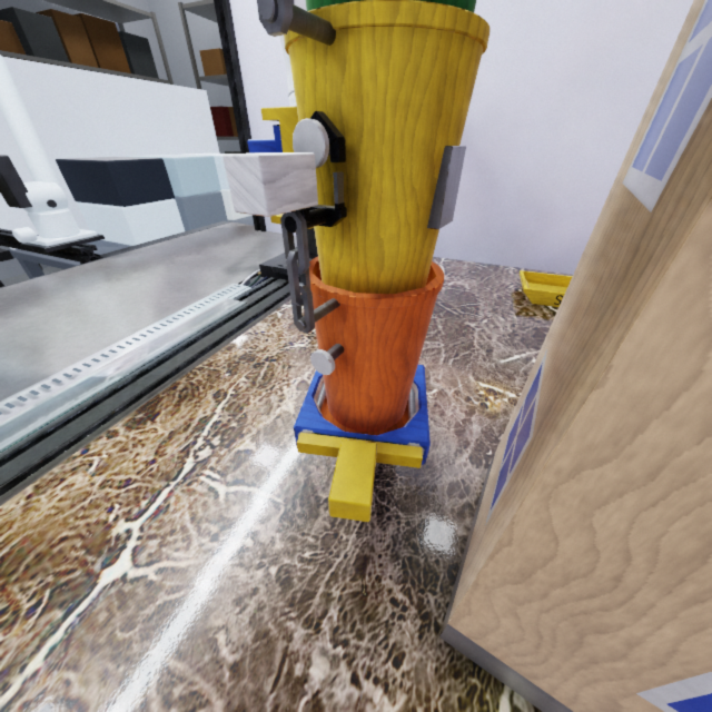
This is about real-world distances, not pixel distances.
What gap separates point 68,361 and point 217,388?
0.20m

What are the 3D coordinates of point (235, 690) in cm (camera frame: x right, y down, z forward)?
(-5.7, 15.8, 14.2)

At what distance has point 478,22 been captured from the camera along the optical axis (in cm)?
7.6

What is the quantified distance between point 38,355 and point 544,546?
1.698 ft

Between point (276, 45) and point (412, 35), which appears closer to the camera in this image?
point (412, 35)

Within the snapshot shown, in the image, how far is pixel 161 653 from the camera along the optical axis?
0.15 meters

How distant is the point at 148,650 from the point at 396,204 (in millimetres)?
238

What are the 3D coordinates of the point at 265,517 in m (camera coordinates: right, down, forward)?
(-0.063, 0.112, 0.207)

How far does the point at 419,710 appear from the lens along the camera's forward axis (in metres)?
0.14

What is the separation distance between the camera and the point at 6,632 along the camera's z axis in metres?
0.16

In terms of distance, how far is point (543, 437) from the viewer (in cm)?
8.3

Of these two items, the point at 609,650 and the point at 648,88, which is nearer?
the point at 609,650

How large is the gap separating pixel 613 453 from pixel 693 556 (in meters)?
0.03

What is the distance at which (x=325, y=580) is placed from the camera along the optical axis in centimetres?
17.8

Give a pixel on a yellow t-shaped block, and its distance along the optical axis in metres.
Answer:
[342, 501], 0.123 metres

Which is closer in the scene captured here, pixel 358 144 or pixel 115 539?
pixel 358 144

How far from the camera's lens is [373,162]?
0.291 feet

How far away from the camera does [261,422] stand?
0.910 feet
